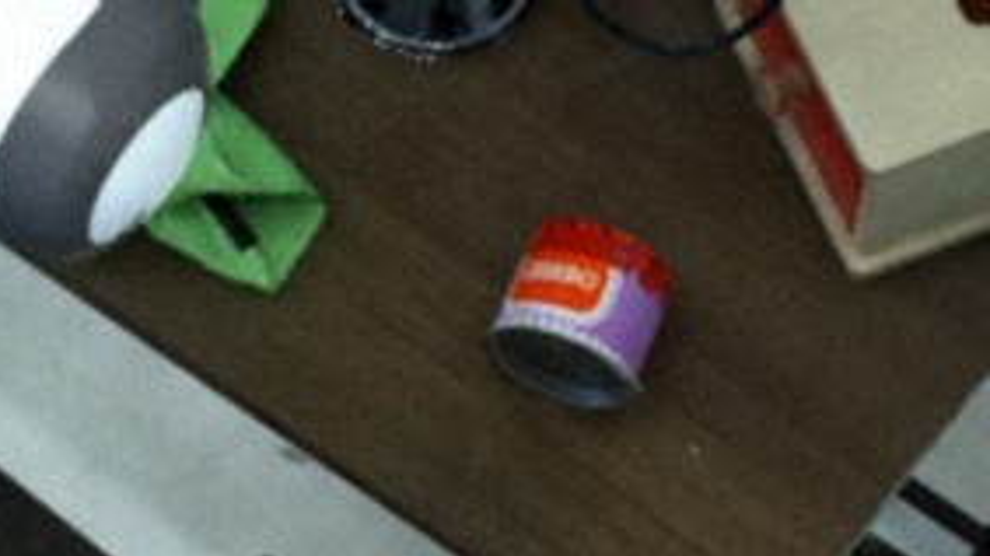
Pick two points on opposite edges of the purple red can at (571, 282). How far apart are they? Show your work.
True size: about 6.3 cm
Edges: (521, 263), (660, 318)
Size in pixels = sqrt((660 - 521)^2 + (318 - 263)^2) = 149 px
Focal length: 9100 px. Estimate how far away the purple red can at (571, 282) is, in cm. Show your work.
Depth = focal length * true size / size in pixels = 9100 * 6.3 / 149 = 384.8 cm
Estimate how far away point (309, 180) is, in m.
3.887
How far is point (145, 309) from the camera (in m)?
3.865
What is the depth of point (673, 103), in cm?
389.8
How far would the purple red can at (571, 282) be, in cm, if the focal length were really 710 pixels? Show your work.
Depth = focal length * true size / size in pixels = 710 * 6.3 / 149 = 30.0 cm
